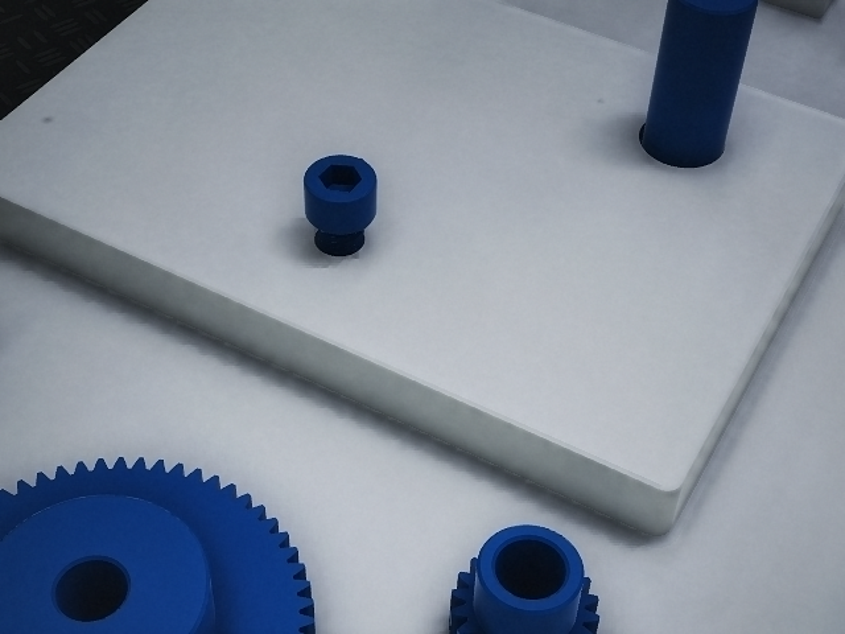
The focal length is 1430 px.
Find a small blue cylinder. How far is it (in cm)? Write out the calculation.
Location: (345, 209)
Endpoints: (340, 154), (340, 255)
Size in the image = 255 − 154 = 101 px
Real size ≈ 1.8 cm
Depth = focal length × real size / size in the image = 1430 × 1.8 / 101 = 25.5 cm
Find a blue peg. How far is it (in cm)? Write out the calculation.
Location: (692, 128)
Endpoints: (655, 71), (738, 87)
Size in the image = √((738 − 655)² + (87 − 71)²) = 85 px
Real size ≈ 1.6 cm
Depth = focal length × real size / size in the image = 1430 × 1.6 / 85 = 26.9 cm
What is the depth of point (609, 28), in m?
0.331
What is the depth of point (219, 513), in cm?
22.3
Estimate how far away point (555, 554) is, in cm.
20.9
